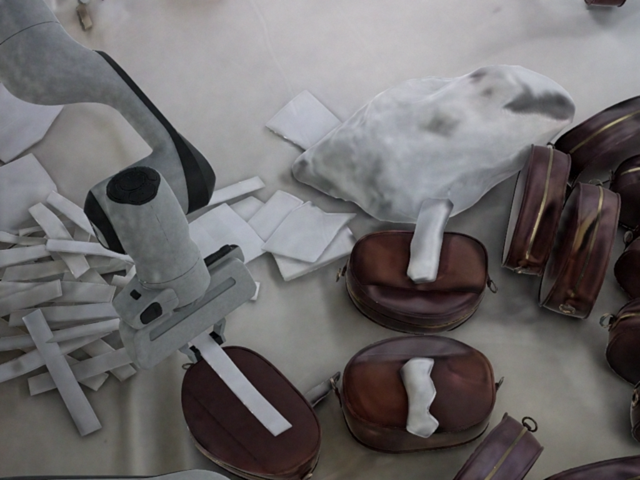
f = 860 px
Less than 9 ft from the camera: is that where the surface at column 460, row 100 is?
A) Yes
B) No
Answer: A
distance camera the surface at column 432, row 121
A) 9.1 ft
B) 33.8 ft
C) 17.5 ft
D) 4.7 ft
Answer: D
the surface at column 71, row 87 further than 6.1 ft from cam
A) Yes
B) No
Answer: B
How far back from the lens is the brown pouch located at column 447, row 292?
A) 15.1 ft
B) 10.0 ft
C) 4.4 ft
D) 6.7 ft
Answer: C
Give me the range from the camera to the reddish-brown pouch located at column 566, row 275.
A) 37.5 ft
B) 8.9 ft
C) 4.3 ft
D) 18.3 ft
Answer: C
